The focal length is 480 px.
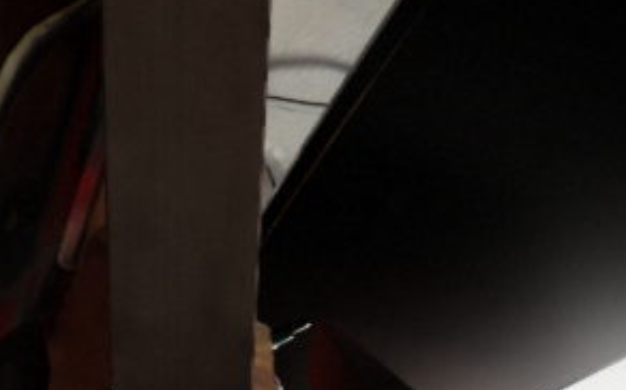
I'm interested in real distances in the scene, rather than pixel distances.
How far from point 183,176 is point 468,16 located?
28.8cm

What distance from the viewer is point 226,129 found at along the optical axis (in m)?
0.065

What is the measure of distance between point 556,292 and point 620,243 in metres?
0.066

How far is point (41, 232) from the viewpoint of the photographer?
13.4 cm

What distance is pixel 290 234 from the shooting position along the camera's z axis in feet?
1.446

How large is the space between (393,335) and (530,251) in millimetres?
155

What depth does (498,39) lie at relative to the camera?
1.073ft

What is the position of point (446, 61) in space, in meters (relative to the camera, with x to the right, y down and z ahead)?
(0.074, -0.081, 0.336)

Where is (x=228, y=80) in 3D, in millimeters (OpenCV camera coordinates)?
(-12, -15, 64)

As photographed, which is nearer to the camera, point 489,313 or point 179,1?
point 179,1

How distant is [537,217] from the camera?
421 millimetres

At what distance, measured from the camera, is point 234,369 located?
7.1cm

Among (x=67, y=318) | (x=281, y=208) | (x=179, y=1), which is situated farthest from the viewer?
(x=281, y=208)

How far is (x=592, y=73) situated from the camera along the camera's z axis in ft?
1.121

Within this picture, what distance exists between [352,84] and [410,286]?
8.45 inches

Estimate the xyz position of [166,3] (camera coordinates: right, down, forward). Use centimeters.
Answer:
(-1.9, -2.5, 6.1)

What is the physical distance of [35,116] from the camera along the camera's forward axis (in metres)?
0.095

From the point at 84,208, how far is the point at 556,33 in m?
0.283

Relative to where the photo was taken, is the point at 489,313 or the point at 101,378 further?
the point at 489,313

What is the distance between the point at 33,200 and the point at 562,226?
40.2 cm

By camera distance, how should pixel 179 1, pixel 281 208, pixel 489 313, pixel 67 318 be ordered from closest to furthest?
pixel 179 1 → pixel 67 318 → pixel 281 208 → pixel 489 313

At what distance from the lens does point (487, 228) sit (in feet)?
1.412
